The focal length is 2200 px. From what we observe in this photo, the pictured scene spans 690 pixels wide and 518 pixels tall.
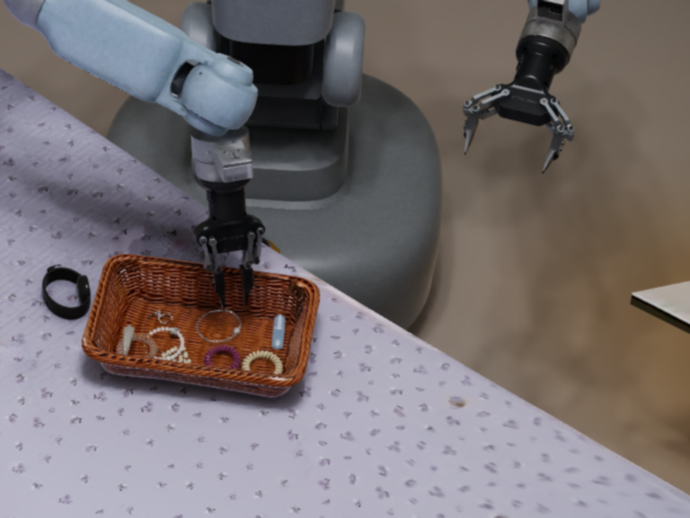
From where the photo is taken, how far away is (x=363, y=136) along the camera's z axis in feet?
11.770

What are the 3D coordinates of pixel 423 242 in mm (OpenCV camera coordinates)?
(124, -26, 3470)

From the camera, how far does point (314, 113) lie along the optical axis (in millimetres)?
3448

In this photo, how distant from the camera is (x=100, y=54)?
278.3 cm

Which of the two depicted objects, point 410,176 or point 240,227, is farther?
point 410,176

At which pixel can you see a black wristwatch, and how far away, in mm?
(64, 272), 3013 mm

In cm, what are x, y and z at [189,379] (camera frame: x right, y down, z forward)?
(-20.5, 15.9, 289.3)

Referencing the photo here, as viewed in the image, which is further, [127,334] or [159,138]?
[159,138]

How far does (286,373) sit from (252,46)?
1.888 ft

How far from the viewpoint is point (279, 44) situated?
3.157 metres

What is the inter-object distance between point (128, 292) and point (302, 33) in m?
0.461

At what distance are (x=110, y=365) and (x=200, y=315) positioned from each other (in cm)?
16.7

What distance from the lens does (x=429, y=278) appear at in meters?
3.558

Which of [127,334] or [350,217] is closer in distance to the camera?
[127,334]

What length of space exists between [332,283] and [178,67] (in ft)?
2.247

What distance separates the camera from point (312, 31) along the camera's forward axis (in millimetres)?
3146

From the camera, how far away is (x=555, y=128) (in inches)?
114.14

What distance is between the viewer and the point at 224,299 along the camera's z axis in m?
2.922
